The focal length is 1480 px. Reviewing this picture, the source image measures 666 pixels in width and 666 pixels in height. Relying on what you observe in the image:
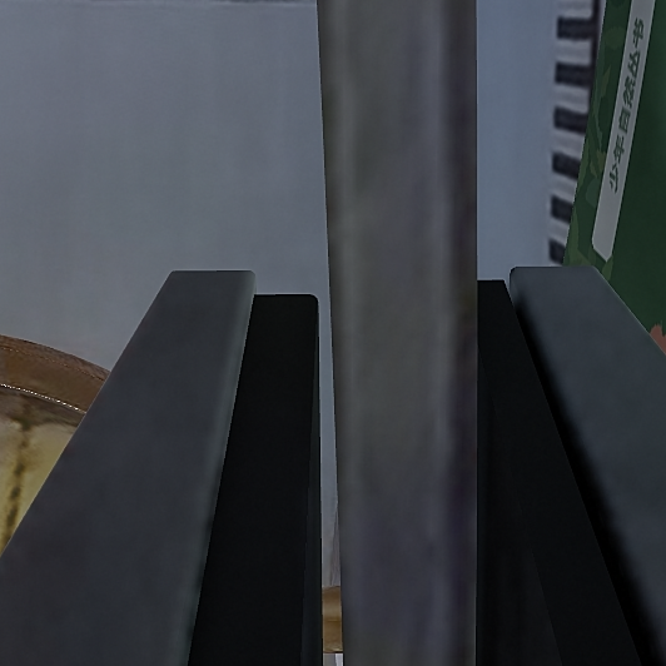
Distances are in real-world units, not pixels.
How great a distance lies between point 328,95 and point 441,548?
18 millimetres

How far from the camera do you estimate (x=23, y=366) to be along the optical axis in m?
0.42

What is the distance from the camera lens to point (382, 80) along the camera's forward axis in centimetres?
5.1

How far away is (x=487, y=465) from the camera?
0.186ft

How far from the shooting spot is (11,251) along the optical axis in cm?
55.5

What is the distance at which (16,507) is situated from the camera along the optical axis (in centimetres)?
40.0

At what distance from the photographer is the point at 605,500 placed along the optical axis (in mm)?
47

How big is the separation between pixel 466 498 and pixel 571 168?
0.30 meters

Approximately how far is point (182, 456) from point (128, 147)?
1.694 feet

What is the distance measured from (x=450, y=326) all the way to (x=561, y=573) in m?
0.01

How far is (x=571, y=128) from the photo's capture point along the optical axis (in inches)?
13.82

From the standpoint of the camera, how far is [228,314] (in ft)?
0.21

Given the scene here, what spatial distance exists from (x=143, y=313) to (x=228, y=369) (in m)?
0.51

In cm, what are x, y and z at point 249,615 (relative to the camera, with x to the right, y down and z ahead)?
(-0.2, 0.8, 4.1)

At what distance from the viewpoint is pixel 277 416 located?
55 mm

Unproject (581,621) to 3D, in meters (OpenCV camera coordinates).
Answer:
(0.007, 0.008, 0.040)

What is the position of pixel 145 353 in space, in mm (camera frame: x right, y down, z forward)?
(-8, 1, 59)
